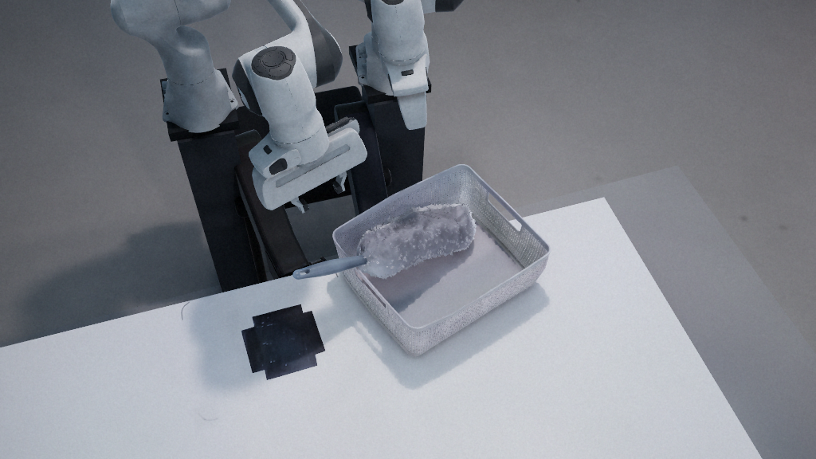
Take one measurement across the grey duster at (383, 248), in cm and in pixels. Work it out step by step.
Physical size: about 10.5 cm
Opposite edges: (375, 225), (393, 274)
Size in pixels = sqrt((393 - 375)^2 + (274 - 225)^2) = 52 px
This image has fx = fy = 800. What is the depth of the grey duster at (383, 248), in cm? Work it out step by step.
Depth = focal length * physical size / size in pixels = 800 * 10.5 / 52 = 161.5 cm
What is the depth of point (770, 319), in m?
2.490
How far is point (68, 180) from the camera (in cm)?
277.9
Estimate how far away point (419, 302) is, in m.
1.604
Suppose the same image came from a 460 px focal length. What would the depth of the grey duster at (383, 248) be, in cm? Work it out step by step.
Depth = focal length * physical size / size in pixels = 460 * 10.5 / 52 = 92.9 cm
